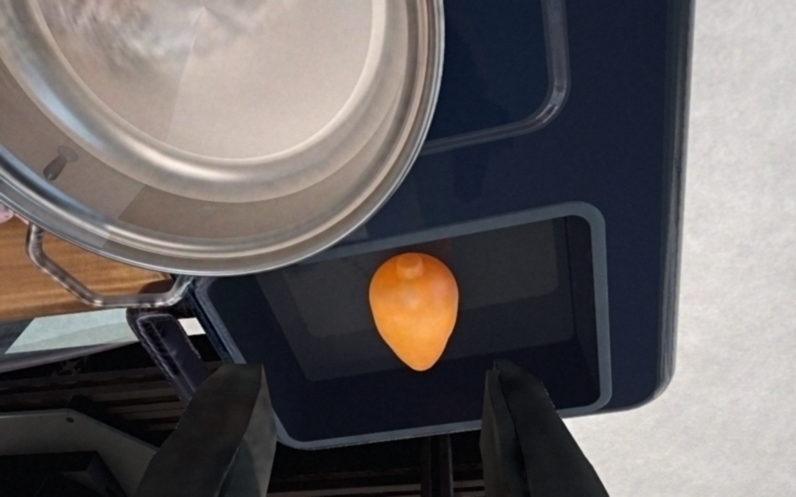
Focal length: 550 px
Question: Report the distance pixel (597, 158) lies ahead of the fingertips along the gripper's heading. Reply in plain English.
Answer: Estimated 55 millimeters.

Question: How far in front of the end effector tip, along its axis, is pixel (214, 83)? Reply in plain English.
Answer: 43 millimeters.

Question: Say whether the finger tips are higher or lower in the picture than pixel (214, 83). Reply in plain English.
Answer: In the picture, the finger tips appear lower than pixel (214, 83).

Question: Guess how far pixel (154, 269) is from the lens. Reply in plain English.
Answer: 123 millimeters, roughly.

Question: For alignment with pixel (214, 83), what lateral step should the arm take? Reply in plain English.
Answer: Roughly 38 millimeters left for pixel (214, 83).

